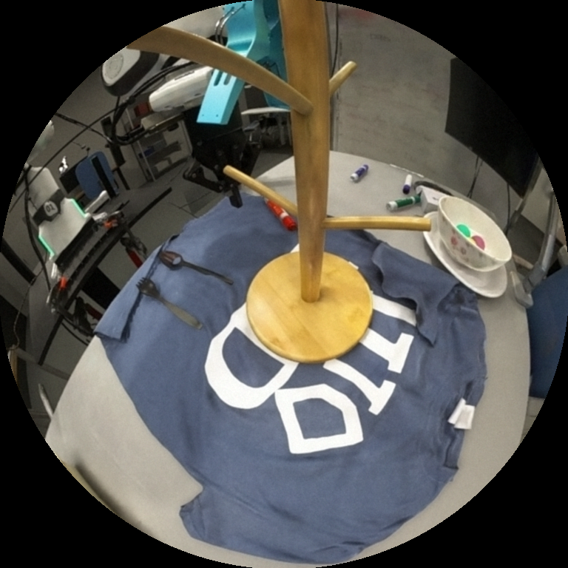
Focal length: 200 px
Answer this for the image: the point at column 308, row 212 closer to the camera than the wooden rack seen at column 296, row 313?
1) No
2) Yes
2
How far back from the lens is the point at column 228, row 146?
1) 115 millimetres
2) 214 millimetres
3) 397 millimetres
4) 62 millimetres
2
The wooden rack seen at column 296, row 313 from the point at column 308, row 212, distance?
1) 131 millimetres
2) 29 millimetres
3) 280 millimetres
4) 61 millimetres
1
